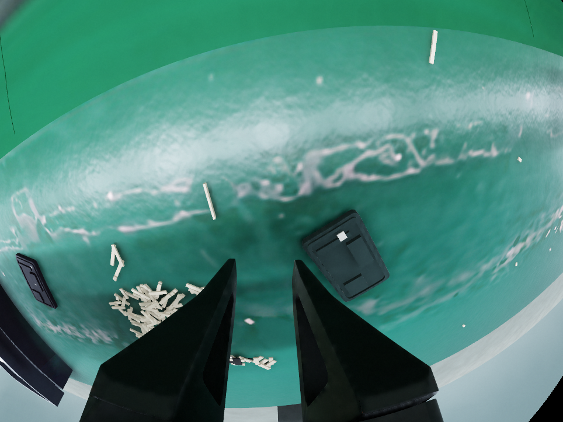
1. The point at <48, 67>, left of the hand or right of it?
Left.
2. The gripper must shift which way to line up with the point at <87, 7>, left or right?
Left.
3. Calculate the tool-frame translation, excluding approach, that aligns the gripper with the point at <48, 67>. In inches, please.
Left by 6.4 in, up by 4.4 in.
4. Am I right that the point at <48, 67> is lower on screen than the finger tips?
No.
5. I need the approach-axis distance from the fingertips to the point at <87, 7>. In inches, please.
2.7 in.
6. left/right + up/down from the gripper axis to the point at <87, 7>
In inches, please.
Left by 4.8 in, up by 5.8 in.
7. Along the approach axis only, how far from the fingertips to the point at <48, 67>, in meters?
0.063 m.
